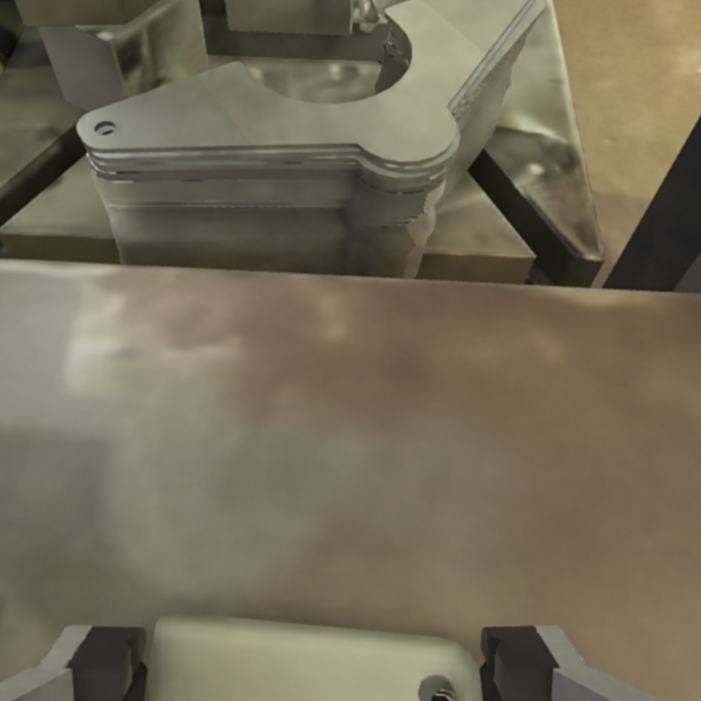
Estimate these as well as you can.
- Range to pixel (67, 307)? Tell me briefly.
- Pixel (67, 307) has a depth from the camera of 23.2 cm.
- I need to know which is nearer the camera, pixel (8, 669) or pixel (370, 214). Use a full sentence.
- Looking at pixel (8, 669) and pixel (370, 214), the camera sits closer to pixel (8, 669).
- How far do you reckon pixel (247, 31) is from pixel (228, 638)? Use a full sentence.
- Taking depth into account, pixel (247, 31) and pixel (228, 638) are 33.3 cm apart.
- Which of pixel (228, 638) and pixel (247, 31) is the camera farther from? Use a full sentence.
- When pixel (228, 638) and pixel (247, 31) are compared by camera distance, the farther is pixel (247, 31).
- Pixel (79, 537) and pixel (309, 409): distance? Tell me briefly.
- Pixel (79, 537) and pixel (309, 409) sit about 7.8 cm from each other.
- Compute the depth of pixel (79, 537) in camera coordinates. Tell me briefly.
- The picture puts pixel (79, 537) at a depth of 18.7 cm.
- Say the depth of pixel (309, 409). Tell me briefly.
- Measured from the camera, pixel (309, 409) is 21.3 cm away.
